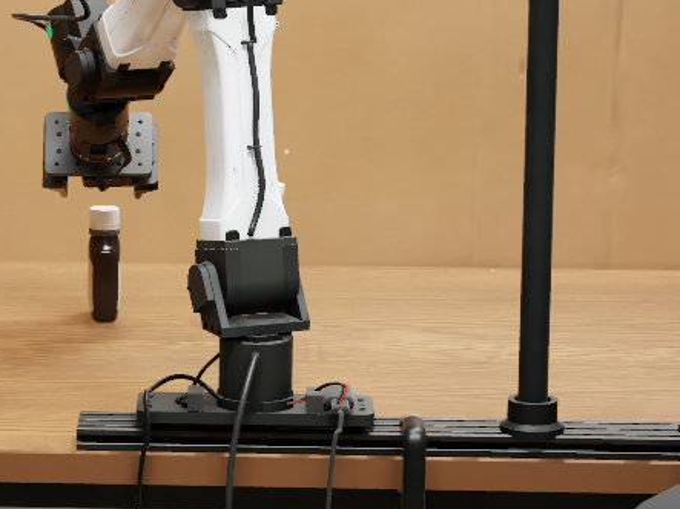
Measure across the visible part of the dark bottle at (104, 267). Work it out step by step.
True size: about 9.4 cm
Edges: (104, 227), (104, 323)
Apparent size = 323 - 227 = 96 px
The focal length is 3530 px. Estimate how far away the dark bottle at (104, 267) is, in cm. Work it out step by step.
Depth = focal length * true size / apparent size = 3530 * 9.4 / 96 = 345.6 cm
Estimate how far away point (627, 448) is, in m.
2.960
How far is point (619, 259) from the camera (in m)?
3.732
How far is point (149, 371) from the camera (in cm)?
326.3
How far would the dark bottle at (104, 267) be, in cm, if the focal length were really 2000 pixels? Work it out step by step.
Depth = focal length * true size / apparent size = 2000 * 9.4 / 96 = 195.8 cm
